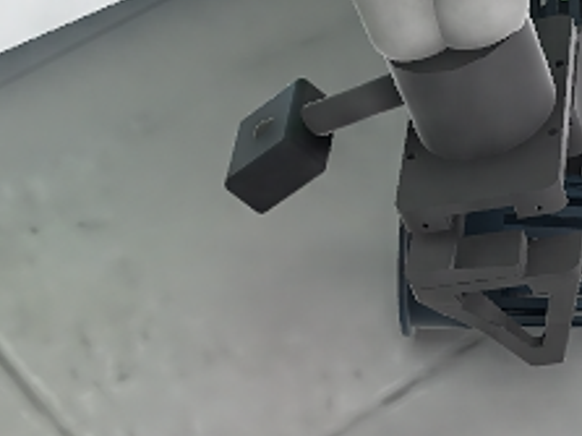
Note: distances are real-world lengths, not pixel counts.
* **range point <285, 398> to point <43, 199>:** 183 millimetres.
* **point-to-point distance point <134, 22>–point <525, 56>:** 352 millimetres.
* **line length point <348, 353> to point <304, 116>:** 123 millimetres.
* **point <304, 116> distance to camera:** 806 millimetres.
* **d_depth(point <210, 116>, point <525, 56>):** 243 millimetres.
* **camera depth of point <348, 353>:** 874 millimetres.
